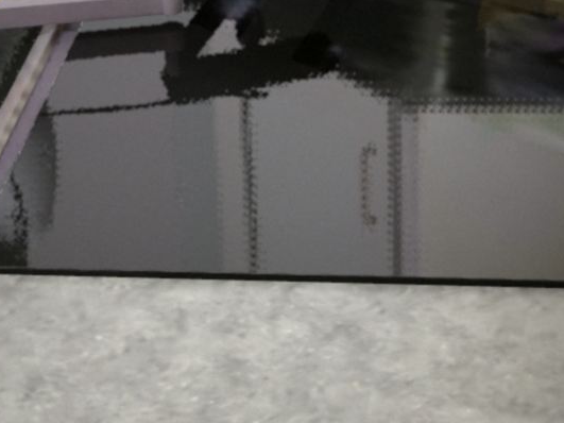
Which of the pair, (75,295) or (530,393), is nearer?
(530,393)

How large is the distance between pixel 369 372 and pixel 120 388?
163 mm

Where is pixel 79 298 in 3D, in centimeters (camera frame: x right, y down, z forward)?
(-14.2, 6.1, 169.7)

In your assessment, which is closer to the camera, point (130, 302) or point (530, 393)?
point (530, 393)

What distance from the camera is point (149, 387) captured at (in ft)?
5.211

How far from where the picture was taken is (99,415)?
1.561m

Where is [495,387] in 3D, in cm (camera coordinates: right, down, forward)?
(13.8, 11.4, 157.2)

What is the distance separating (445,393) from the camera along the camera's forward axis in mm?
1568

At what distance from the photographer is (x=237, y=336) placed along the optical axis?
1.642 metres

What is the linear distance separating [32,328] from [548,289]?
357 mm

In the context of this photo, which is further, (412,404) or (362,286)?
(362,286)

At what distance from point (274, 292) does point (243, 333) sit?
0.190ft

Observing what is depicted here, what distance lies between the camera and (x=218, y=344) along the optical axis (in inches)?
64.30

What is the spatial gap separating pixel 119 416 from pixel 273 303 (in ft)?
0.559

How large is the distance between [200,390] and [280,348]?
7.3cm

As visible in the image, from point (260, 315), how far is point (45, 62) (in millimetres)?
462

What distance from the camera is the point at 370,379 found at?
158.6 cm

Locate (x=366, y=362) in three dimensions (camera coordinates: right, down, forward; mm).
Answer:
(56, 100, 1605)

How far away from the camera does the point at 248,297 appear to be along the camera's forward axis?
5.542ft

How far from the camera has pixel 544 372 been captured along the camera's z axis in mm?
1586

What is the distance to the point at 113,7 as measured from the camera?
209.6 cm
